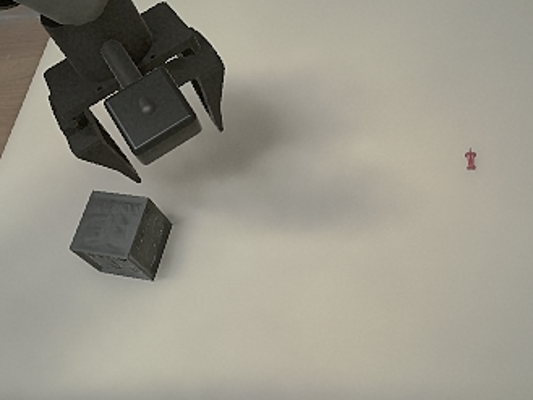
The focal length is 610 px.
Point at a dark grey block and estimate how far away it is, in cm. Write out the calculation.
Pixel: (138, 225)
Endpoints: (81, 220), (165, 248)
Size in the image = sqrt((165 - 81)**2 + (248 - 220)**2) = 89 px
Real size ~ 7.4 cm
Depth = focal length * real size / size in the image = 610 * 7.4 / 89 = 50.7 cm
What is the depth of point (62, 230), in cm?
56.2
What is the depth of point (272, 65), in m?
0.596
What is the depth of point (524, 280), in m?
0.445
